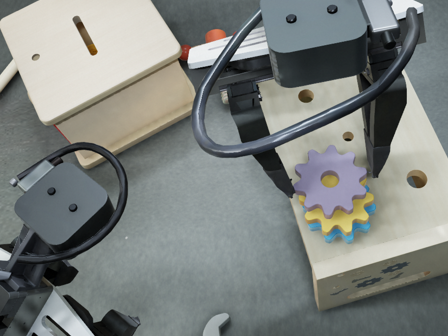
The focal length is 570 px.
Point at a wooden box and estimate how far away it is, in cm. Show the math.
Pixel: (79, 90)
Endpoints: (30, 101), (170, 30)
Size in the image = √((170 - 30)² + (101 - 30)²) = 157 px
True size ≈ 14.9 cm
Distance = focal length · true size / size in the image = 570 · 14.9 / 157 = 54.1 cm
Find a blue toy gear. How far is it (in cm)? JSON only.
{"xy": [367, 227], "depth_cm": 41.5}
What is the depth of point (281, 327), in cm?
51.8
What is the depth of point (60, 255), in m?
0.351
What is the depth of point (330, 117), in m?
0.238
